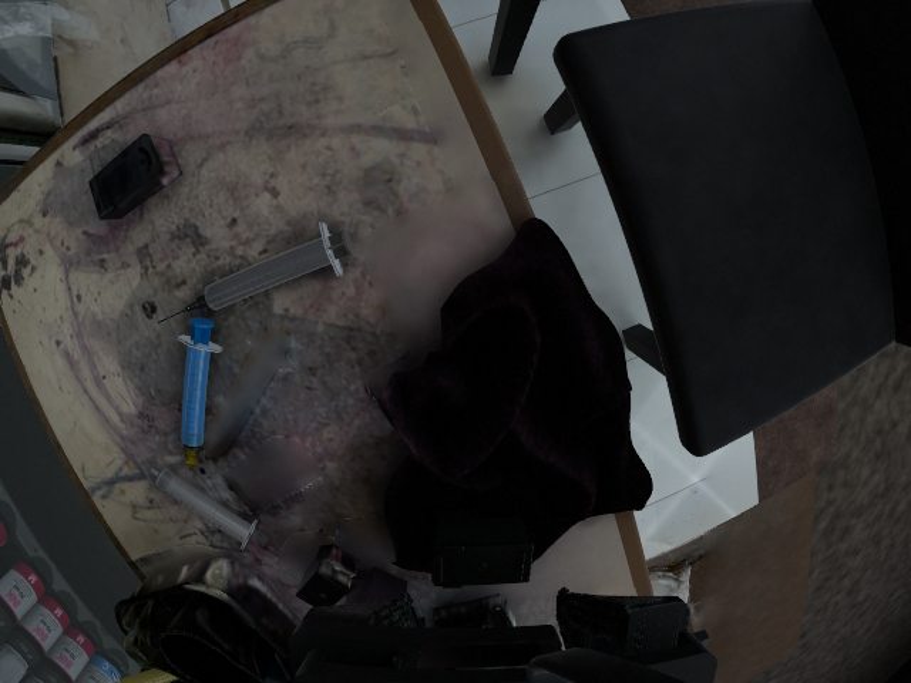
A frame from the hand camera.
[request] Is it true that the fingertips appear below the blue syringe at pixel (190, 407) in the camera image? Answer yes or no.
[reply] yes
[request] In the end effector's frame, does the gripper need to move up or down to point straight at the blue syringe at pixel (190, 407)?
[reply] up
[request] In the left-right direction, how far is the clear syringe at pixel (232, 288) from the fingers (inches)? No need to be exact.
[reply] left 5
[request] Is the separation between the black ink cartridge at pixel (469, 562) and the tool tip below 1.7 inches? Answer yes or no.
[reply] no
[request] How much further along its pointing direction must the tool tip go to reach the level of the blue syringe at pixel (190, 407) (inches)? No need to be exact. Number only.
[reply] 2
